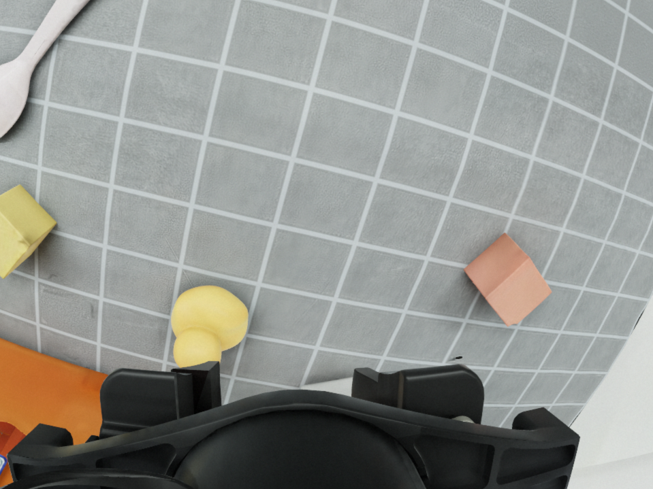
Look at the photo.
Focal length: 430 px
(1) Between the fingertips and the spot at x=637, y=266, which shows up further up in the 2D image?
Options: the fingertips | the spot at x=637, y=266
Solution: the spot at x=637, y=266
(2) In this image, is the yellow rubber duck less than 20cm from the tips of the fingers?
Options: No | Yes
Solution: Yes
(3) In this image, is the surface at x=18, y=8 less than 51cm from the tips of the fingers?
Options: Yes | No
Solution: Yes
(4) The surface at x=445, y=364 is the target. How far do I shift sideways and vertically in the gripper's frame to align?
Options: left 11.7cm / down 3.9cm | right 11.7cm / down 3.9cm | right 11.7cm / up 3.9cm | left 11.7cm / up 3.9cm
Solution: right 11.7cm / down 3.9cm
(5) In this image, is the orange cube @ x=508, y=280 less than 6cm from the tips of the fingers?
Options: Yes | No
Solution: No
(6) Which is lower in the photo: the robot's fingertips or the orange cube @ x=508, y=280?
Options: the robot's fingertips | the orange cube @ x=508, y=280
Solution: the robot's fingertips
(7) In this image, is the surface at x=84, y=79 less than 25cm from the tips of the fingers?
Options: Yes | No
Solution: Yes
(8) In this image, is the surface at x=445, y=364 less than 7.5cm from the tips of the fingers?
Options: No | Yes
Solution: No
